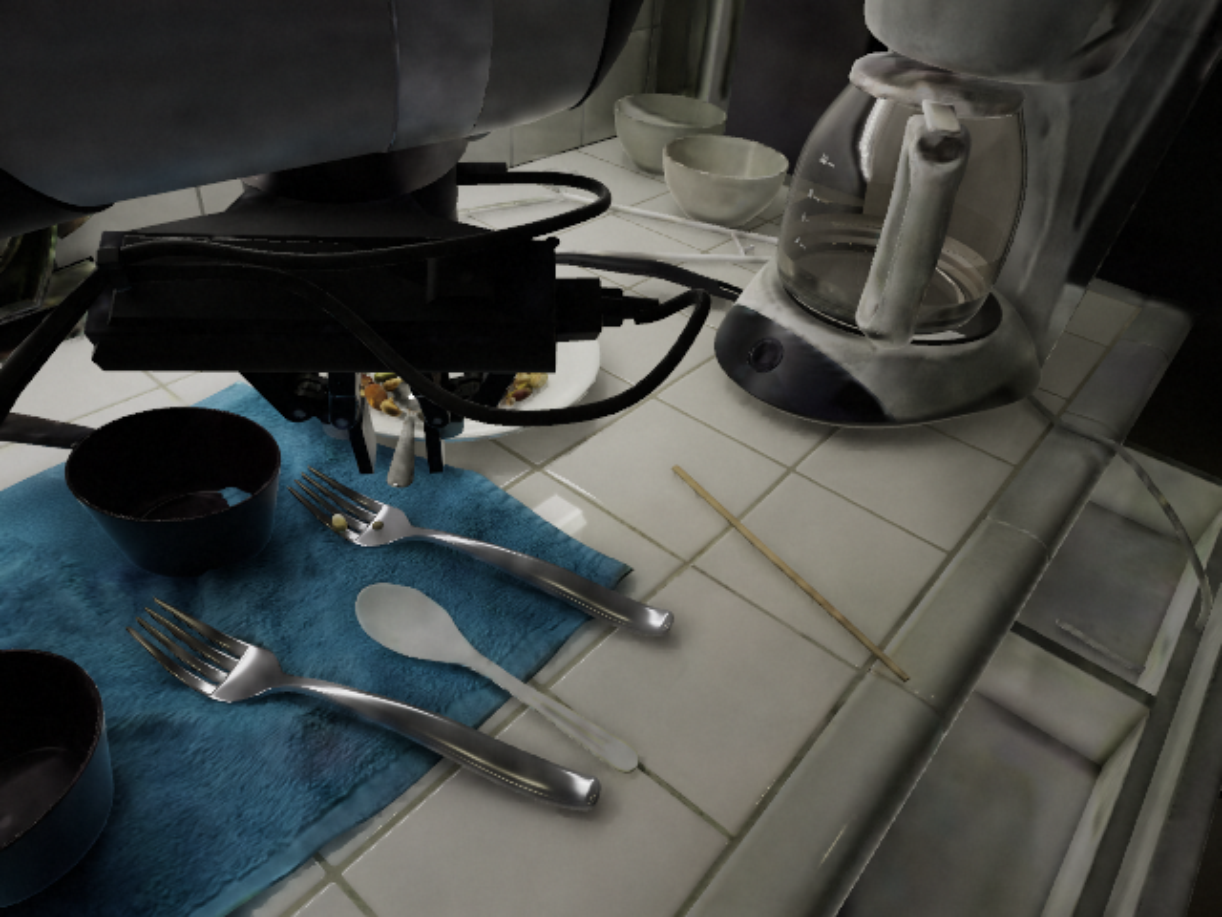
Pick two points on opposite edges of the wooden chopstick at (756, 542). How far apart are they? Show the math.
Real size ≈ 17.8 cm
Edge pixels: (673, 466), (907, 679)
Size in pixels = √((907 − 673)² + (679 − 466)²) = 316 px
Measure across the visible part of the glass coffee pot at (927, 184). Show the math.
Real size ≈ 13.9 cm
Edge pixels: (792, 176), (1015, 232)
Size in pixels = √((1015 − 792)² + (232 − 176)²) = 230 px
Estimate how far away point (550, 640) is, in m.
0.390
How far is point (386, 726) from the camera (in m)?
0.335
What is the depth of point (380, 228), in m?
0.256
